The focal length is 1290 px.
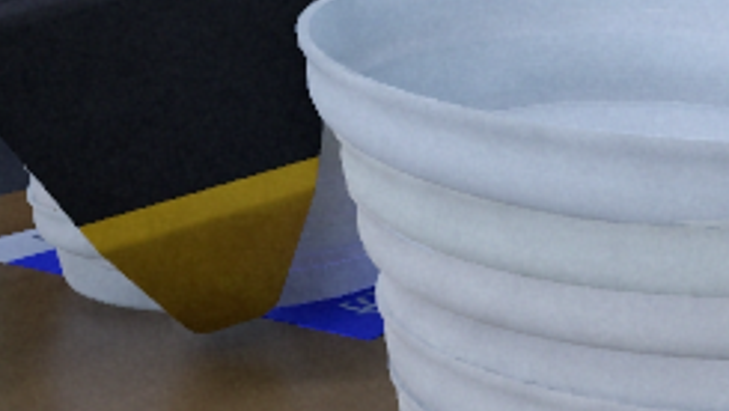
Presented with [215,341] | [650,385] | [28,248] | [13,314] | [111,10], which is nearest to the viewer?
[650,385]

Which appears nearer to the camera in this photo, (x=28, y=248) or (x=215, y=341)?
(x=215, y=341)

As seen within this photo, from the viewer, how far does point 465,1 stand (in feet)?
0.557

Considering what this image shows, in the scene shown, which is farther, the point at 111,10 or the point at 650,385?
the point at 111,10

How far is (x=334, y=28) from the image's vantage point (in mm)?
150

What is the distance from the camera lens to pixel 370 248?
0.134 metres

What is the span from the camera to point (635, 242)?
0.105m

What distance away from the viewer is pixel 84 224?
0.603 feet

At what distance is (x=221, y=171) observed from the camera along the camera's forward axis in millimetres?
186

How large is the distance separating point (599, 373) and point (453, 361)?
0.016 meters

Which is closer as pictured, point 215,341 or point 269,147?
point 269,147

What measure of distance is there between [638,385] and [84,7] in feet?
0.325

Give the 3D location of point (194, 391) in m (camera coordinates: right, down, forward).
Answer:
(-0.025, 0.028, 0.195)

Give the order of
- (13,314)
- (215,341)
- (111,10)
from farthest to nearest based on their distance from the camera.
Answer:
(13,314), (215,341), (111,10)

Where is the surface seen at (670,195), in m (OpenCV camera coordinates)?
(0.024, -0.001, 0.101)

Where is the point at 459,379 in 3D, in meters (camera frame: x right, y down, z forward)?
(0.009, 0.017, 0.126)

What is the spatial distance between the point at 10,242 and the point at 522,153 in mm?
207

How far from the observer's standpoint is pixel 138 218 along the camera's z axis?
0.185m

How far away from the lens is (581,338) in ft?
0.367

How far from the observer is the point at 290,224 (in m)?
0.196

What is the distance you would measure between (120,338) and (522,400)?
116 mm

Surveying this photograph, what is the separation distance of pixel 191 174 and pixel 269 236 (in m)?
0.018
